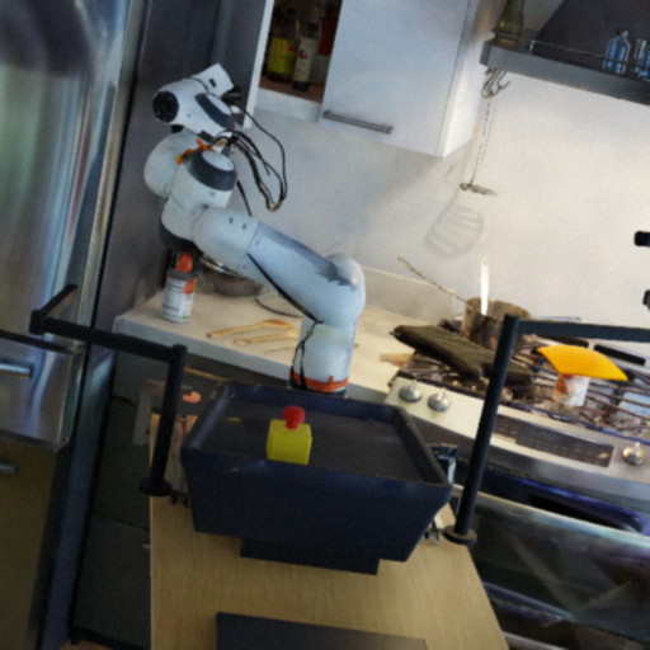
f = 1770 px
<question>Checking: how far is the dark oven mitts @ (466,353) from my camera right now?
1) 0.59 m 2) 4.18 m 3) 2.18 m 4) 1.14 m</question>
<answer>2) 4.18 m</answer>
<question>Please report the distance between the lens and the cabinet door @ (399,64).
1) 7.03 m 2) 4.20 m 3) 11.74 m 4) 2.52 m</question>
<answer>2) 4.20 m</answer>
<question>Which lies at the greater depth: the tin can @ (178,307) or the spot at pixel (221,443)?
1) the spot at pixel (221,443) 2) the tin can @ (178,307)</question>
<answer>2) the tin can @ (178,307)</answer>
<question>How far does the camera sit from the spot at pixel (599,636)?
1) 4.02 m 2) 2.40 m</question>
<answer>1) 4.02 m</answer>
<question>How far do you reckon the cabinet door @ (399,64) is from the tin can @ (178,307)?
1) 0.79 m 2) 0.44 m</question>
<answer>1) 0.79 m</answer>
<question>Of the spot at pixel (457,33) and the spot at pixel (381,649), which lies nearer to the camera?
1) the spot at pixel (457,33) 2) the spot at pixel (381,649)</question>
<answer>2) the spot at pixel (381,649)</answer>
<question>How far back from the lens is the spot at pixel (453,347)?
1) 4.21 m 2) 2.44 m</question>
<answer>1) 4.21 m</answer>
<question>Find the distance between the dark oven mitts @ (466,353) and the spot at pixel (381,649).
1) 0.69 m 2) 1.50 m 3) 3.23 m 4) 0.32 m</question>
<answer>2) 1.50 m</answer>
